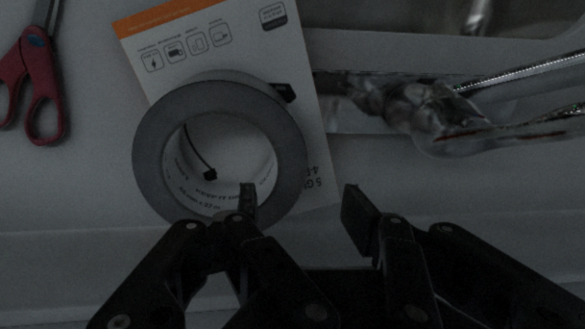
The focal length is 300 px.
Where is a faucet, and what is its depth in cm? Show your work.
Pixel: (507, 88)
Edges: (536, 61), (545, 93)
Apparent size = sqrt((545 - 536)^2 + (93 - 61)^2) = 33 px
True size: about 2.5 cm
Depth = focal length * true size / apparent size = 300 * 2.5 / 33 = 22.7 cm
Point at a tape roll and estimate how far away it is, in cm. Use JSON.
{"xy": [255, 106], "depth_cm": 18.0}
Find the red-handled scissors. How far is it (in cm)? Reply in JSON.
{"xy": [17, 63], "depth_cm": 23.5}
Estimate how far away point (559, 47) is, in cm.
29.8
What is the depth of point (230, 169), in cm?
25.4
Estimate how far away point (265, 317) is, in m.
0.079
